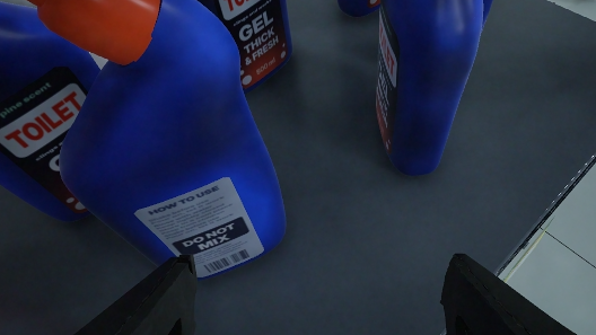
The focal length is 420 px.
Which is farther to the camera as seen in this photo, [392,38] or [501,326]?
[392,38]

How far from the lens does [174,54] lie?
149 millimetres

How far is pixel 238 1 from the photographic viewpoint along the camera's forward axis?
0.310 metres

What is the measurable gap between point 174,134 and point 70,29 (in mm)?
53

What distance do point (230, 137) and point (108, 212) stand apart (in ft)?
0.220

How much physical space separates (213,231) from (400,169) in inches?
5.90

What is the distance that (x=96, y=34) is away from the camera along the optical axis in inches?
5.25

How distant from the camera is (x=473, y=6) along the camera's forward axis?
0.673 feet

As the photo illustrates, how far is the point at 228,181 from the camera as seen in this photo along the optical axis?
0.207 metres

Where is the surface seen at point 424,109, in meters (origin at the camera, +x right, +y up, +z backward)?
(0.076, 0.035, -0.249)

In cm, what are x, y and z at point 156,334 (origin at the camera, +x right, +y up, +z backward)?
(-2.6, -3.0, -7.9)

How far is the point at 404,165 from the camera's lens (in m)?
0.307

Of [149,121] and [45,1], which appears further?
[149,121]

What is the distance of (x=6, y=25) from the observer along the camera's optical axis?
0.222 meters

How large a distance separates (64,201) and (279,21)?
216 mm

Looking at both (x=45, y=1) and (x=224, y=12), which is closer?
(x=45, y=1)

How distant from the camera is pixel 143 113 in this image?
0.162 metres

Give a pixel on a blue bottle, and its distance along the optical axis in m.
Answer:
[421, 38], 0.212 m
